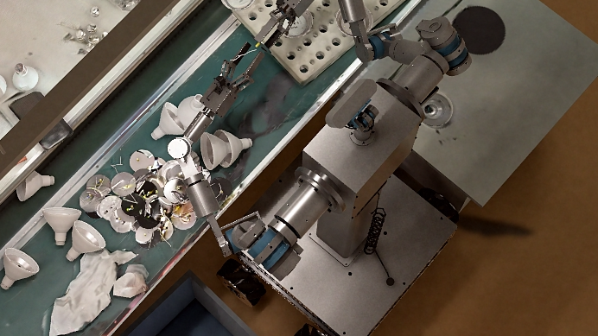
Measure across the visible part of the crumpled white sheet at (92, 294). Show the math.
Real span ~ 13.4 cm
Endpoints: (71, 281), (108, 304)
Apparent span = sqrt((108 - 71)**2 + (304 - 281)**2) = 44 px
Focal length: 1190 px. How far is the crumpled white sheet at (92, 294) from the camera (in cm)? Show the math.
Depth = focal length * real span / apparent span = 1190 * 13.4 / 44 = 362.4 cm
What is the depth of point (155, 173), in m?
3.732
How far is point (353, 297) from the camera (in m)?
3.993
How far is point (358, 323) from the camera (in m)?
3.964
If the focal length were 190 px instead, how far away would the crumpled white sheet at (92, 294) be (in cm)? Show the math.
Depth = focal length * real span / apparent span = 190 * 13.4 / 44 = 57.9 cm
